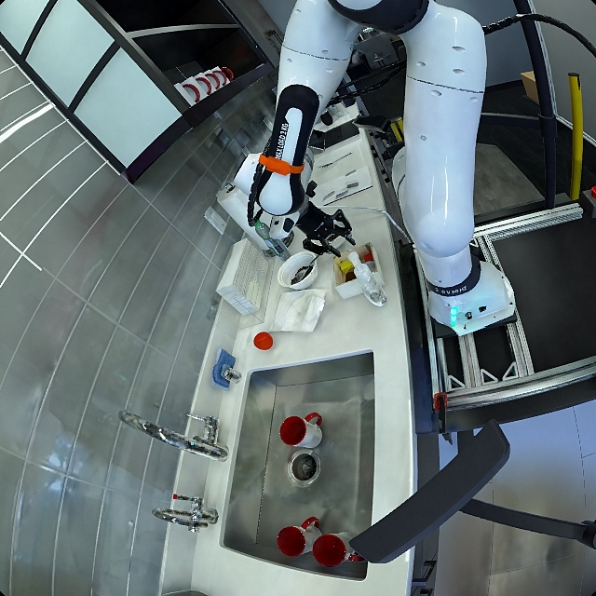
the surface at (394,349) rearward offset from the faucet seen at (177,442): 24.2 centimetres
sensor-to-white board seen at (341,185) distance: 124.8 centimetres
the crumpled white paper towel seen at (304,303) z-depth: 90.4 centimetres
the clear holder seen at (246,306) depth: 92.9 centimetres
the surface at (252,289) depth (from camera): 103.7 centimetres
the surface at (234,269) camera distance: 97.0 centimetres
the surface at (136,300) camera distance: 71.4 centimetres
